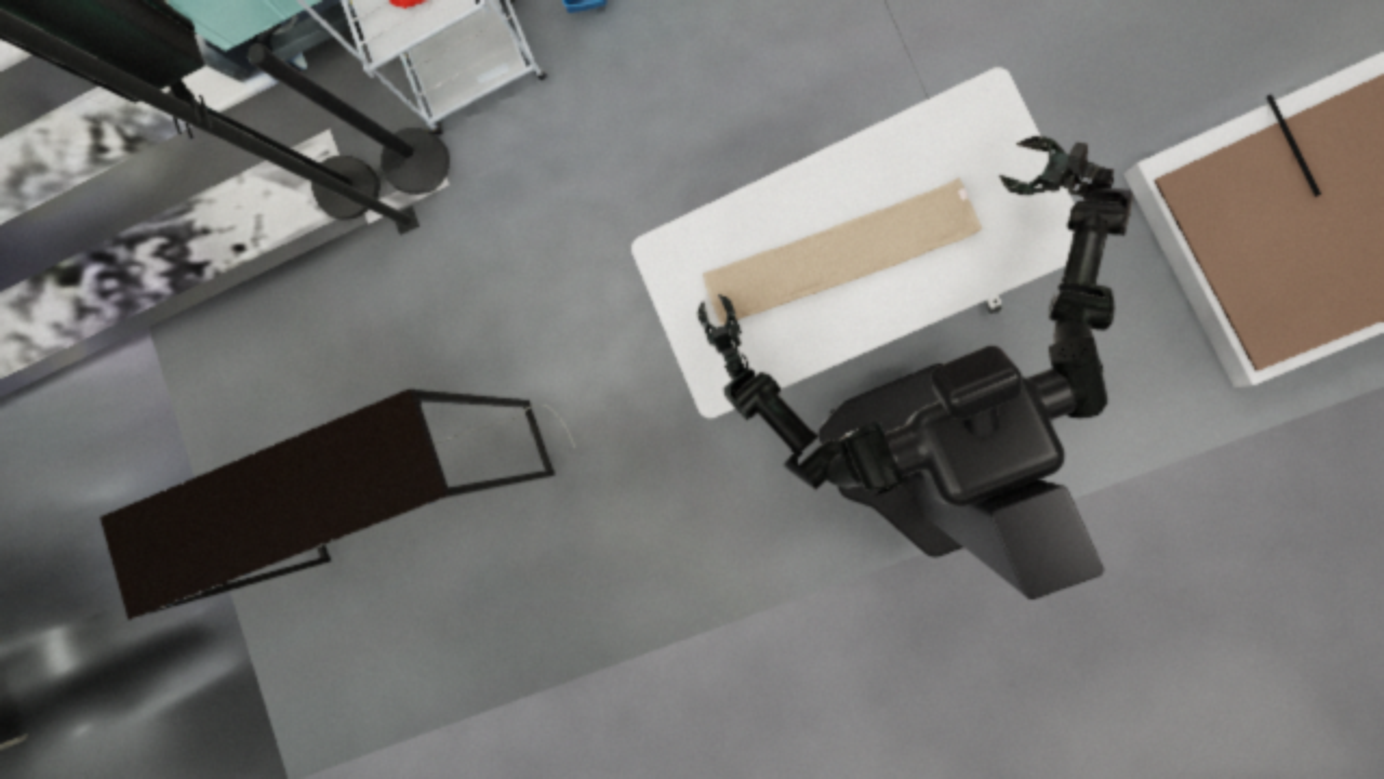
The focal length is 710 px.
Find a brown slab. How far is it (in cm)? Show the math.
Location: (1240, 213)
Edges: (1267, 125), (1361, 330)
Size in pixels = √((1361 - 1267)² + (330 - 125)²) = 226 px
Real size ≈ 77.2 cm
Distance = focal length · real size / size in pixels = 710 · 77.2 / 226 = 242.5 cm
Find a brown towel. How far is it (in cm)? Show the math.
Location: (866, 234)
Edges: (711, 302), (972, 204)
Size in pixels = √((972 - 711)² + (302 - 204)²) = 279 px
Real size ≈ 78.4 cm
Distance = focal length · real size / size in pixels = 710 · 78.4 / 279 = 199.5 cm
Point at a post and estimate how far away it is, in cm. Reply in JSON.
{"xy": [422, 159], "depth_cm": 311.5}
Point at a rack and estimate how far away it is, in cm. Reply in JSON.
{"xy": [483, 40], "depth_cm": 305.1}
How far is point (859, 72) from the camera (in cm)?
286.5
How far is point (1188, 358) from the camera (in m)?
2.618
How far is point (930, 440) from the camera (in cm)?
145.4
